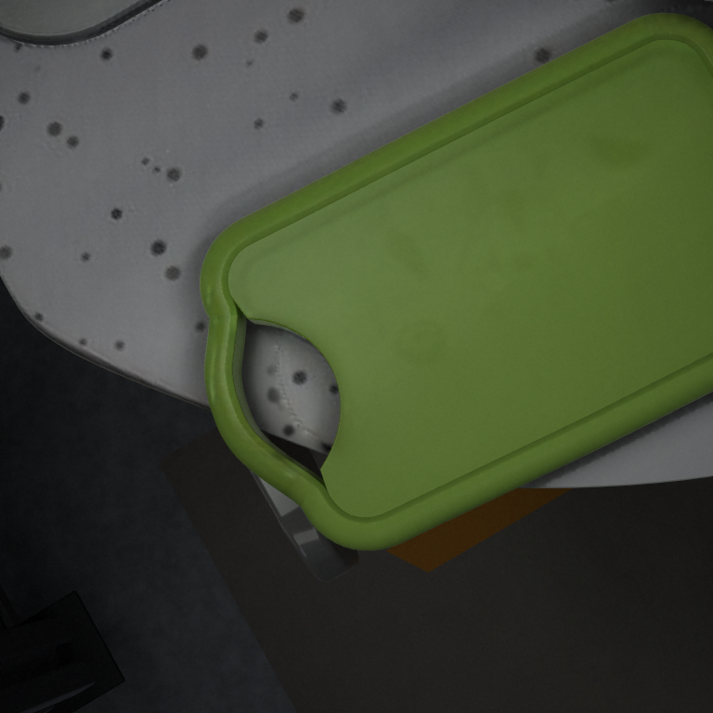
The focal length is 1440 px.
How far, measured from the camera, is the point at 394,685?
33.55 inches

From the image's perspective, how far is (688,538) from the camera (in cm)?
84.2

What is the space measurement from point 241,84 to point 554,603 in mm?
581

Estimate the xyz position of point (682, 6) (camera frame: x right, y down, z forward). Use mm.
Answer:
(71, -76, 314)

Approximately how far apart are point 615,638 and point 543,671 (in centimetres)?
4.6

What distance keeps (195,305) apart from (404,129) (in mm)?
60

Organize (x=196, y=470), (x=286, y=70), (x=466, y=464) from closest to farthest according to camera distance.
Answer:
(x=466, y=464)
(x=286, y=70)
(x=196, y=470)

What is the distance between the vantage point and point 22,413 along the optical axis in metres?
0.893

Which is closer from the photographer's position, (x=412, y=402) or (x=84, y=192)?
(x=412, y=402)

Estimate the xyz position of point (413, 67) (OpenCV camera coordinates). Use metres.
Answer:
(0.013, -0.064, 0.319)

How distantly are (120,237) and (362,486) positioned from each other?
79 mm

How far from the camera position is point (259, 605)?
2.838ft

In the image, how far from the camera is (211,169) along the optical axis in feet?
1.055

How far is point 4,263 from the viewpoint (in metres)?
0.325

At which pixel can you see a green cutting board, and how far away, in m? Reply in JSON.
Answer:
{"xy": [478, 341], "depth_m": 0.301}

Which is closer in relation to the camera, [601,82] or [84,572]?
[601,82]

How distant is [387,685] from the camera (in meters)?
0.853

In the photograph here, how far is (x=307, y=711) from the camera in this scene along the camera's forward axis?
0.856 m
